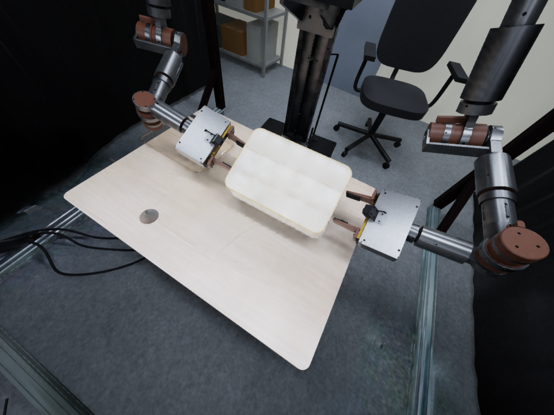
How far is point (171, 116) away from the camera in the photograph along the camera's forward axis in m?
0.531

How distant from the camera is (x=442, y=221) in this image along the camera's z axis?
1.303 m

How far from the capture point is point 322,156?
1.649 ft

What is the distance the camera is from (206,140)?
1.776ft

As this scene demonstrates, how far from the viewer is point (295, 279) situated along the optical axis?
52.7cm

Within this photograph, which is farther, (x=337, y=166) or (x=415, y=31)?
(x=415, y=31)

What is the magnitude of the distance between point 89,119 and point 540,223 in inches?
106.36

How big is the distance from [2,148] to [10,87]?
11.46 inches

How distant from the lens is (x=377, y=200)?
1.550 ft

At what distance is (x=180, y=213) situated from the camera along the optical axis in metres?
0.596

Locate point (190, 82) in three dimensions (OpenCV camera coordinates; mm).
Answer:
(-824, -1191, 1928)

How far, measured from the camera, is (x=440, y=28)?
1.348 metres

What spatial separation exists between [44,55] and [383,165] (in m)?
2.271

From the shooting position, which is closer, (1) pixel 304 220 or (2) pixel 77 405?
(1) pixel 304 220

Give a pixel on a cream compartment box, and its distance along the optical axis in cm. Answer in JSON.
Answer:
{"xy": [276, 160], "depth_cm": 51.6}

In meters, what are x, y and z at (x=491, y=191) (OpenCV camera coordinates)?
(0.423, -0.032, 0.398)

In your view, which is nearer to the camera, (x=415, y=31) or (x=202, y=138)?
(x=202, y=138)

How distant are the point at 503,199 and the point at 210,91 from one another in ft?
6.050
